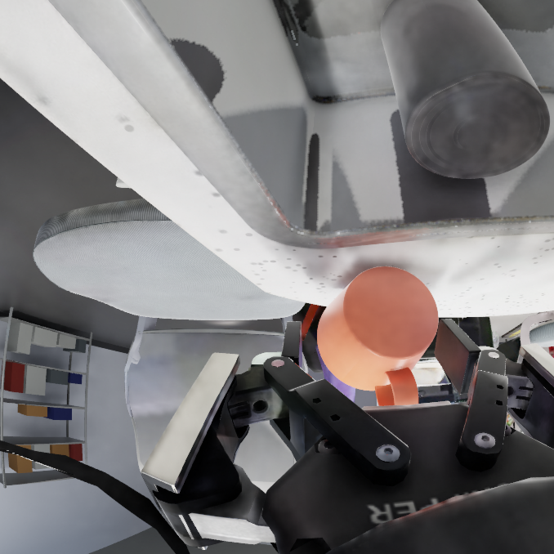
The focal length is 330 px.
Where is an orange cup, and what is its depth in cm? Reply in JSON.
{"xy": [384, 298], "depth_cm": 14.6}
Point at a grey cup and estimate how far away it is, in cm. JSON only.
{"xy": [448, 78], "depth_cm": 6.2}
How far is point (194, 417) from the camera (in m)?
0.080
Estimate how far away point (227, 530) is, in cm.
6.5
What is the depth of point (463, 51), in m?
0.061
